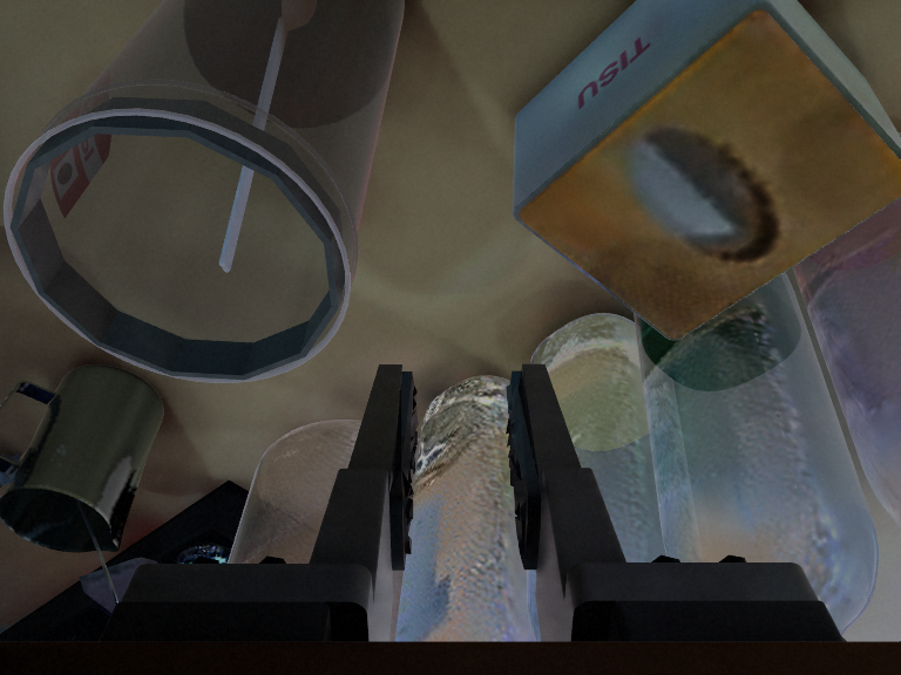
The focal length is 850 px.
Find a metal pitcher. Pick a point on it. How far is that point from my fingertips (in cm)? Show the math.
Where the fingertips would meet: at (461, 402), depth ≈ 16.5 cm
Metal pitcher: at (107, 443), depth ≈ 51.6 cm
Forward = object depth - fingertip depth = 51.6 - 16.5 = 35.1 cm
Right of the fingertips ≈ -20.9 cm
Down from the fingertips ≈ 5.2 cm
Distance = sqrt(forward^2 + right^2 + down^2) = sqrt(35.1^2 + (-20.9)^2 + 5.2^2) = 41.2 cm
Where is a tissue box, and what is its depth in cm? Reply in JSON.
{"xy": [551, 117], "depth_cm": 37.2}
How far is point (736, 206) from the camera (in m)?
0.342
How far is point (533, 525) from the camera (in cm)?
12.9
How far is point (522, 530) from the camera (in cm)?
13.3
